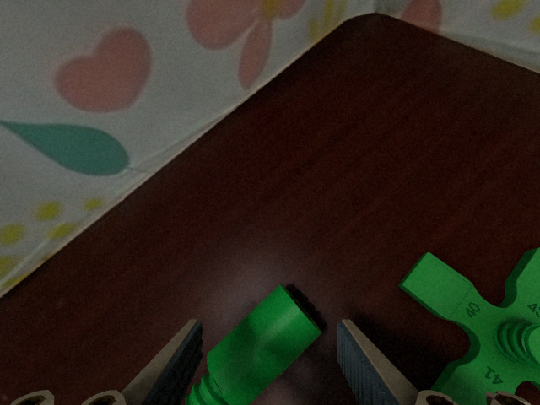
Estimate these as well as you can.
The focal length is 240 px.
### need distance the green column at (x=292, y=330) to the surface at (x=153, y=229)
168 mm

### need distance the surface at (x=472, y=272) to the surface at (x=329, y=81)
229 mm

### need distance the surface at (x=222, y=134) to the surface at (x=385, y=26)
240 mm

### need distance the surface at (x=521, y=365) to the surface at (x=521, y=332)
27 mm

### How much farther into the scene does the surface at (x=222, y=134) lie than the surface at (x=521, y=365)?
129 mm

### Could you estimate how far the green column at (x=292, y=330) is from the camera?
148 mm

